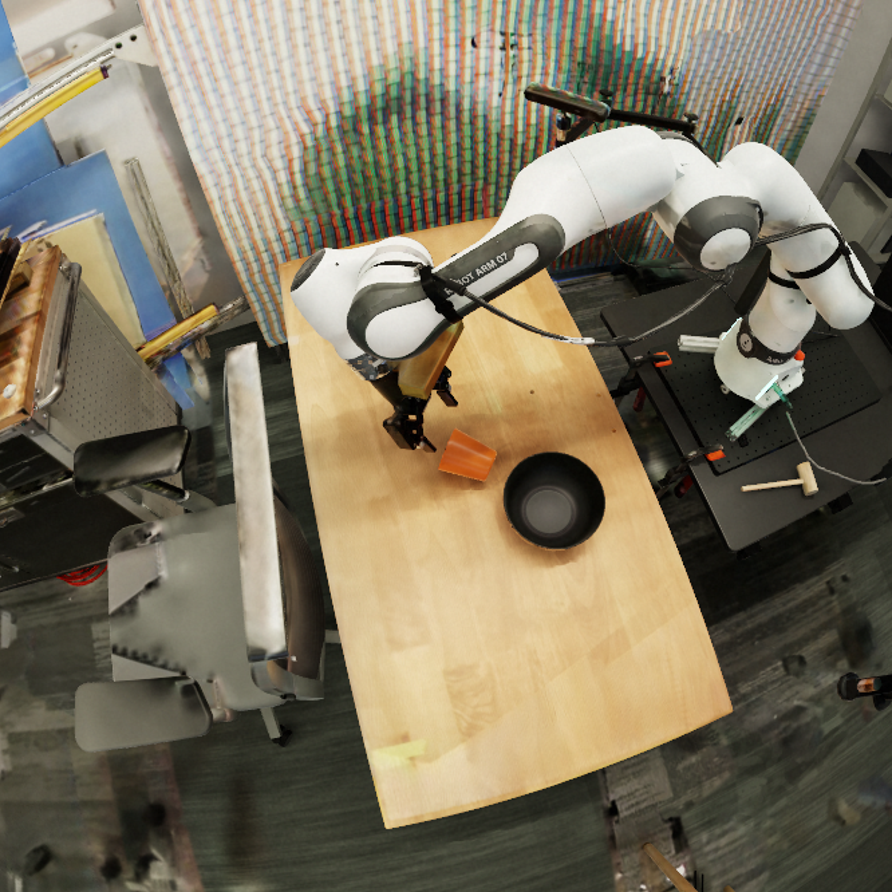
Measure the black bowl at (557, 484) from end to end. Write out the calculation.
Actual span ≈ 17.0 cm
Endpoints: (503, 500), (605, 500)
Span in the image = 605 - 503 = 102 px
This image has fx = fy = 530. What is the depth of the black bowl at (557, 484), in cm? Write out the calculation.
Distance = focal length * actual span / span in the image = 530 * 17.0 / 102 = 88.3 cm
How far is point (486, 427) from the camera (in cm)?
98.7
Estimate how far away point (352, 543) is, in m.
0.900
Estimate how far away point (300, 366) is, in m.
1.068
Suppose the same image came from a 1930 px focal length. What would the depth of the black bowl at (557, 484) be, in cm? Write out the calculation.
Distance = focal length * actual span / span in the image = 1930 * 17.0 / 102 = 321.7 cm
